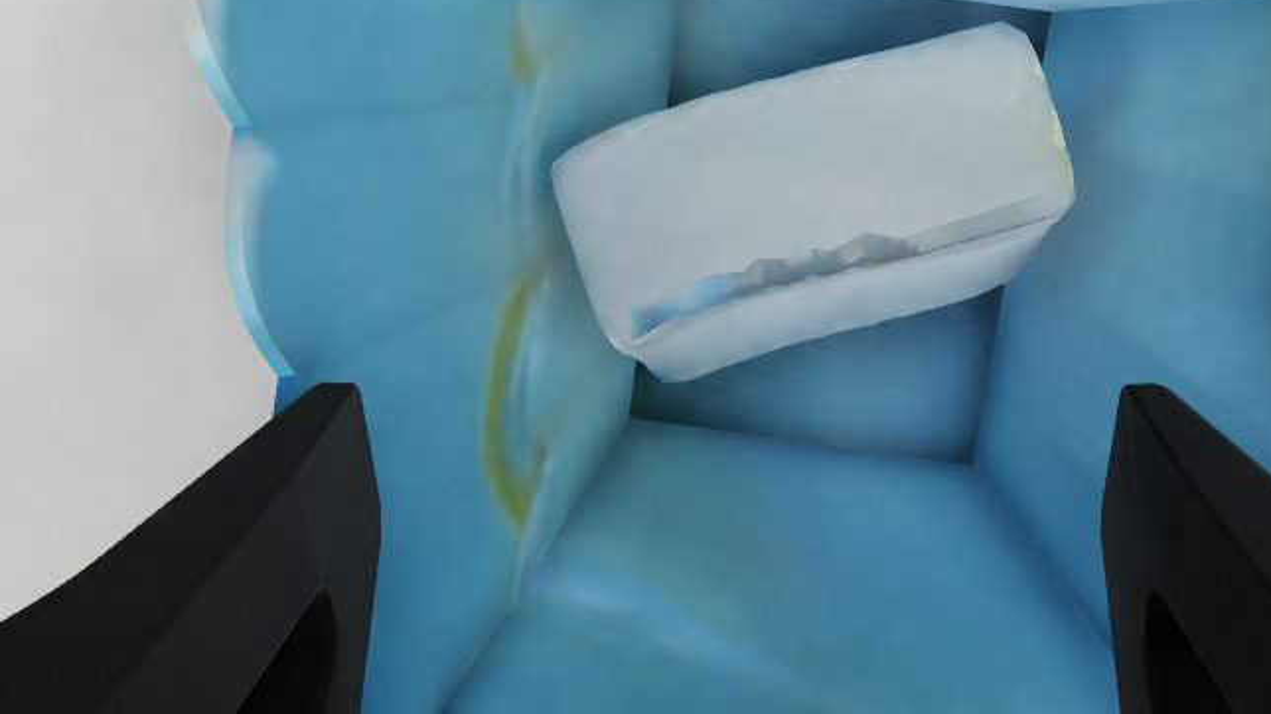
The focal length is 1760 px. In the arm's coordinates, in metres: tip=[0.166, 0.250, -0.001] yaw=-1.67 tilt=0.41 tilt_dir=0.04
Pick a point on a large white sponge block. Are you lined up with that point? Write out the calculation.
Large white sponge block: at (666, 215)
Spot straight below the gripper: (771, 303)
Offset right in the picture ≈ -0.010 m
Offset up in the picture ≈ 0.010 m
Picture right, in the arm's axes = (cos(yaw), sin(yaw)) = (cos(-1.67), sin(-1.67)) = (-0.099, -0.995)
Picture up, in the arm's axes = (-sin(yaw), cos(yaw)) = (0.995, -0.099)
Move = offset right · picture right + offset up · picture up = -0.010 · (-0.099, -0.995) + 0.010 · (0.995, -0.099) = (0.011, 0.009) m
Goal = tip + move = (0.166, 0.250) + (0.011, 0.009) = (0.177, 0.259) m
Distance to move = √(0.011² + 0.009²) = 0.014 m
Lined up (within 0.02 m)? 0.014 < 0.02, so yes
